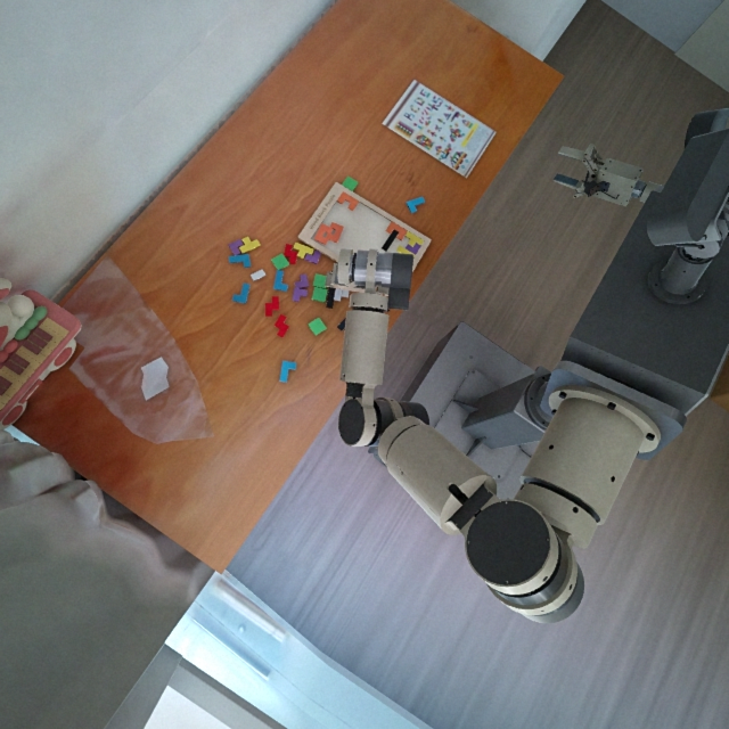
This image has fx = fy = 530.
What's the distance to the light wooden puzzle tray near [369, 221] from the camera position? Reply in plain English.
The scene depth at the light wooden puzzle tray near [369, 221] is 4.1 feet.

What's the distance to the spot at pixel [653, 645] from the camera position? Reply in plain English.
The scene depth at the spot at pixel [653, 645] is 6.1 feet.

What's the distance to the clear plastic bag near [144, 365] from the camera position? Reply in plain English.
The scene depth at the clear plastic bag near [144, 365] is 3.5 feet.

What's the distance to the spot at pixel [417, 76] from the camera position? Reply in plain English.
The scene depth at the spot at pixel [417, 76] is 4.5 feet.

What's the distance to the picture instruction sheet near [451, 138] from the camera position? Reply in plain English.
The scene depth at the picture instruction sheet near [451, 138] is 4.4 feet.

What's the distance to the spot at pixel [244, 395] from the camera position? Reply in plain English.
The scene depth at the spot at pixel [244, 395] is 3.6 feet.

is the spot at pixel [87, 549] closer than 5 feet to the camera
Yes.

